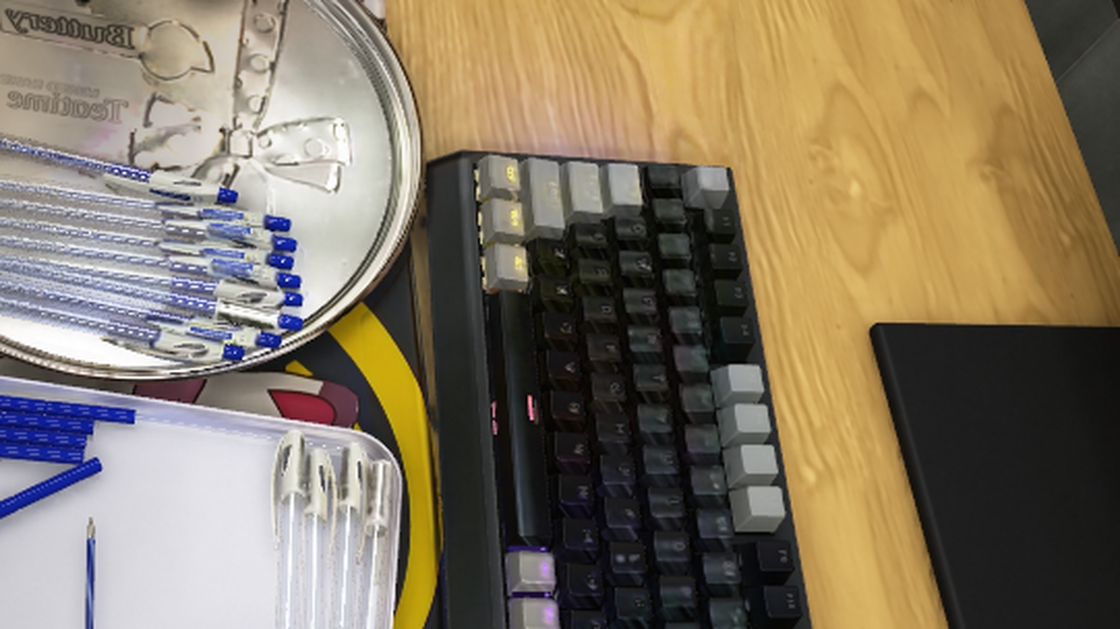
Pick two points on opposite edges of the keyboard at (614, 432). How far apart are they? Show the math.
Physical size ≈ 14.3 cm
Opposite edges: (439, 442), (776, 424)
Size in pixels = √((776 - 439)² + (442 - 424)²) = 337 px
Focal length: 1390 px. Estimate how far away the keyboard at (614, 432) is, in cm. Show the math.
Distance from the camera = focal length · physical size / size in pixels = 1390 · 14.3 / 337 = 59.0 cm
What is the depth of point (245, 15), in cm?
66.9
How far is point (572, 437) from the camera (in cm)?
57.3
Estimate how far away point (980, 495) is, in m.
0.636
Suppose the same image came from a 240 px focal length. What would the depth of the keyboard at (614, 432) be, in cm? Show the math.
Distance from the camera = focal length · physical size / size in pixels = 240 · 14.3 / 337 = 10.2 cm
